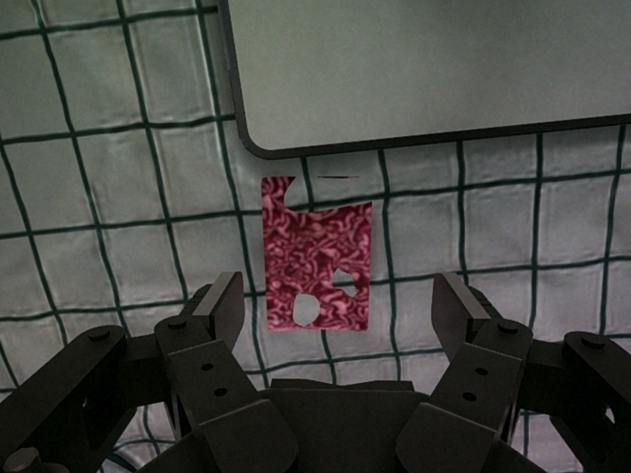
Input: Tell me the distance between the camera and the pink patterned rectangle at (315, 248).
Options: 4.2 inches | 8.5 inches
Output: 8.5 inches
Input: What's the 3D distance the spot at (493, 327) to the pink patterned rectangle at (315, 248)?
Options: 11.6 inches | 7.4 inches | 3.0 inches | 4.7 inches
Output: 4.7 inches
Input: Report the depth value at the spot at (493, 327).
Options: 4.2 inches | 1.2 inches | 2.2 inches | 0.6 inches
Output: 4.2 inches
Input: How long would a straight line from the spot at (377, 164) to the spot at (623, 292) be?
Options: 6.0 inches | 1.2 inches | 2.0 inches | 3.5 inches
Output: 6.0 inches
